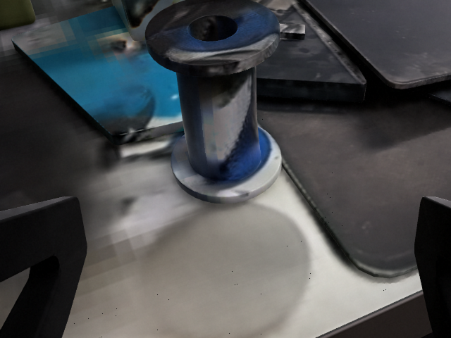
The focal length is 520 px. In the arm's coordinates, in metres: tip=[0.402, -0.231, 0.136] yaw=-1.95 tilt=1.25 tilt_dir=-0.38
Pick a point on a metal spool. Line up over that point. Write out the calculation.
Metal spool: at (247, 158)
Where the gripper would land: below the picture
Error right in the picture ≈ -0.004 m
Error up in the picture ≈ 0.067 m
Picture right, in the arm's axes = (cos(yaw), sin(yaw)) = (cos(-1.95), sin(-1.95)) = (-0.370, -0.929)
Picture up, in the arm's axes = (-sin(yaw), cos(yaw)) = (0.929, -0.370)
Move = error right × picture right + error up × picture up = -0.004 × (-0.370, -0.929) + 0.067 × (0.929, -0.370) = (0.064, -0.021) m
Target = tip + move = (0.402, -0.231) + (0.064, -0.021) = (0.466, -0.252) m
Distance to move = √(0.064² + (-0.021)²) = 0.067 m
Lined up before moving (within 0.02 m)? 0.067 ≥ 0.02, so no
